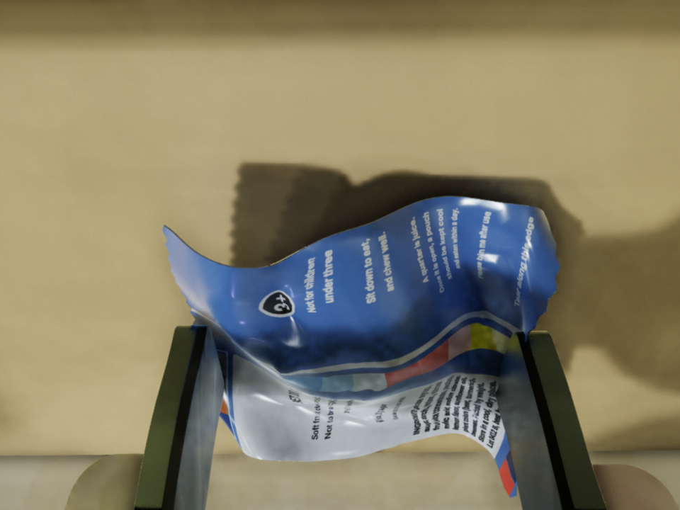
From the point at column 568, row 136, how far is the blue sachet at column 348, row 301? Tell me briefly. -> Looks like 5.0 centimetres.
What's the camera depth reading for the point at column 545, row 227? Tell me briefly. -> Roughly 11.0 centimetres from the viewpoint.
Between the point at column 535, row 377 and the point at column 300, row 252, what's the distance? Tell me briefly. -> Around 4.9 centimetres, point to point.
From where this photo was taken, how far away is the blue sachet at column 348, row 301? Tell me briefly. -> The blue sachet at column 348, row 301 sits about 10.4 centimetres away.
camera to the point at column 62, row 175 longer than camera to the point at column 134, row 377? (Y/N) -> N
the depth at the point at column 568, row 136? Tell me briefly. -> Maybe 10.5 centimetres.
